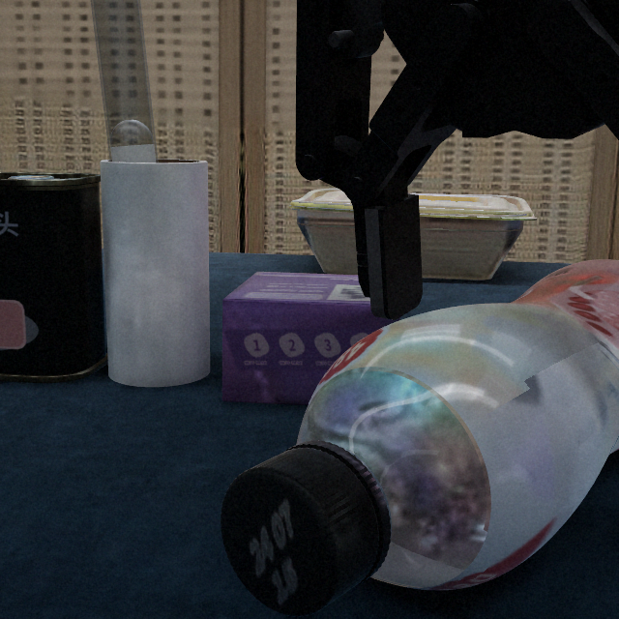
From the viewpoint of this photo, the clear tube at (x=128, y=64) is 34.0 centimetres away.
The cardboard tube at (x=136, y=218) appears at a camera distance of 34.0 centimetres.
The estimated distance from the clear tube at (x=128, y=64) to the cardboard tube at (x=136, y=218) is 6.4 centimetres.
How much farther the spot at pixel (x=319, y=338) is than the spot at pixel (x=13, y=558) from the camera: 11.2 centimetres.
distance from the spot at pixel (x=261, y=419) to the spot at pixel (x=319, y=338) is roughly 3.9 centimetres
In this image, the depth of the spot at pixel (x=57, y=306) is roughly 35.5 centimetres.
